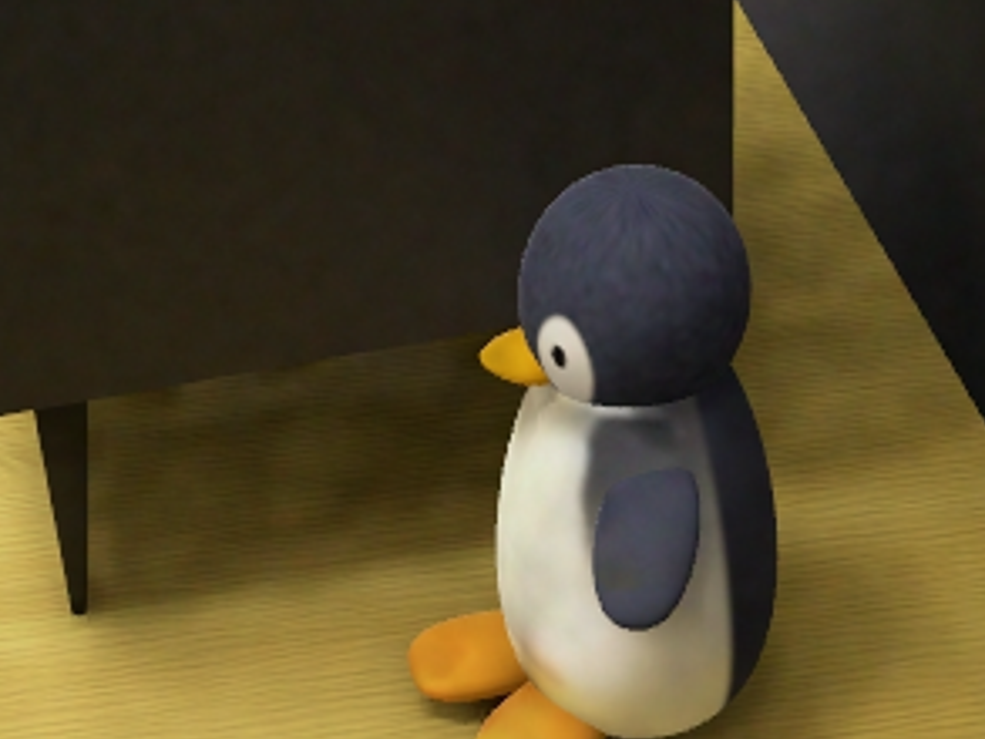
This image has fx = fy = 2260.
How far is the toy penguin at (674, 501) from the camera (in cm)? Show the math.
Real span ≈ 10.7 cm
Edges: (506, 460), (776, 526)
Span in the image = √((776 - 506)² + (526 - 460)²) = 278 px
Distance = focal length · real span / span in the image = 2260 · 10.7 / 278 = 87.0 cm
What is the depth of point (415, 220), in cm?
90.7
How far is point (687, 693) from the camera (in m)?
0.868
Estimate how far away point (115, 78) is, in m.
0.839
